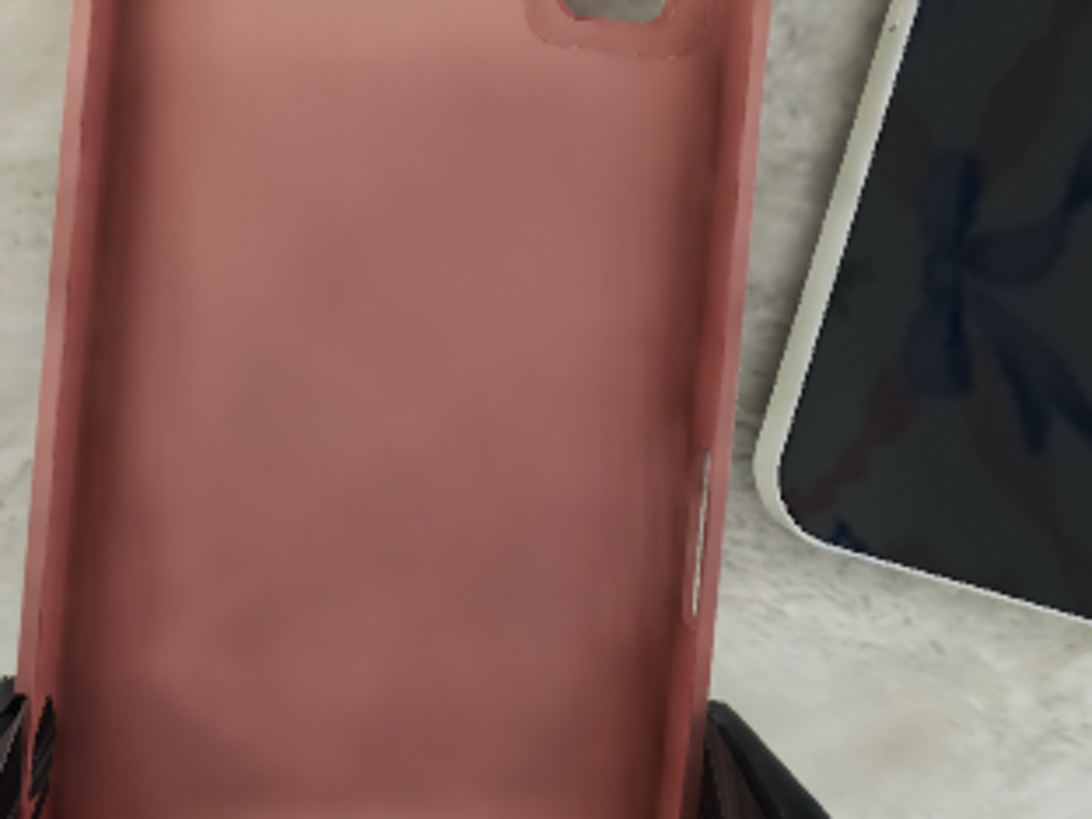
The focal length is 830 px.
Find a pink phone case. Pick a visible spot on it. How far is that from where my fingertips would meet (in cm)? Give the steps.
Where the fingertips would meet: at (365, 736), depth ≈ 9.4 cm
Pink phone case: at (313, 435), depth ≈ 9.7 cm
Ahead = object depth - fingertip depth = 9.7 - 9.4 = 0.3 cm
Right of the fingertips ≈ -0.6 cm
Down from the fingertips ≈ -3.4 cm
Straight-line distance = √(ahead² + right² + down²) = √(0.3² + (-0.6)² + (-3.4)²) = 3.5 cm
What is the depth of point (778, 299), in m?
0.134
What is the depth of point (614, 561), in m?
0.099
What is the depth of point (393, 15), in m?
0.097
